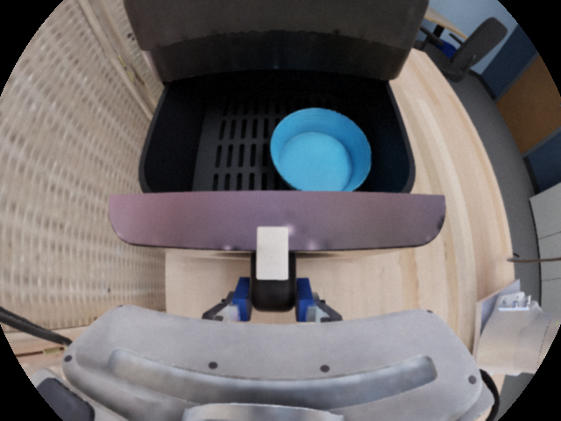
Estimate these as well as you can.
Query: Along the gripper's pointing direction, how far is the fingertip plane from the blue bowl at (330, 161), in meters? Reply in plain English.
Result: 0.116 m forward.
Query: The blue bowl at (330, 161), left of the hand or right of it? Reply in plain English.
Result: My answer: right.
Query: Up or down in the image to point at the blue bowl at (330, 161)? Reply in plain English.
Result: Shift up.
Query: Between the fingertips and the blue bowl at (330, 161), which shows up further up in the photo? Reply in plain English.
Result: In the photo, the blue bowl at (330, 161) appears further up.
